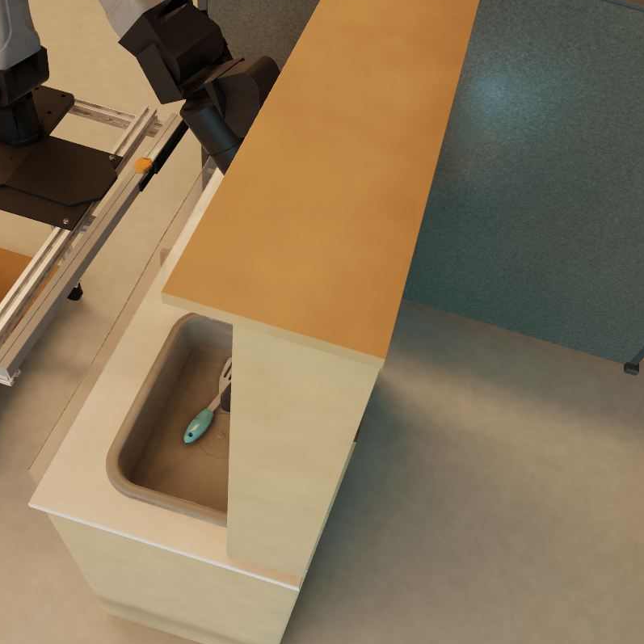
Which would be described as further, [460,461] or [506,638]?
[460,461]

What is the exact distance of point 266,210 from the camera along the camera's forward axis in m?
0.368

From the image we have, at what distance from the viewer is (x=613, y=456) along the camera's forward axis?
1.406 m

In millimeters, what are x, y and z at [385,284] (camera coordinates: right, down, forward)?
(33, -20, 349)

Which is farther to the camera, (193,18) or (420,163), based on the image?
(193,18)

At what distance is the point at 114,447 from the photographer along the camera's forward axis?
72.9 cm

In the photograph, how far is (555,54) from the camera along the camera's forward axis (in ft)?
3.340

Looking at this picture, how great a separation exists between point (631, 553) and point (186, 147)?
1.388 metres

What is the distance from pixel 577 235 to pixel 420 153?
972 mm

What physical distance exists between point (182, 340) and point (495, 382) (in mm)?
852

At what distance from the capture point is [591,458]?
1398 millimetres

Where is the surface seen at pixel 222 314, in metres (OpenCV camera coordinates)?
(-0.048, -0.004, 0.330)

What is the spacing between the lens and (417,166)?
40.4 centimetres

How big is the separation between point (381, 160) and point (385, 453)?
1.014 metres

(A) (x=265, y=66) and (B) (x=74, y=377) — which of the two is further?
(B) (x=74, y=377)

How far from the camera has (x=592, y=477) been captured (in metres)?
1.374

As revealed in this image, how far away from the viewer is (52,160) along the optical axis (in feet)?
2.969

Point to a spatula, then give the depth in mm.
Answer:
(203, 418), 828 mm
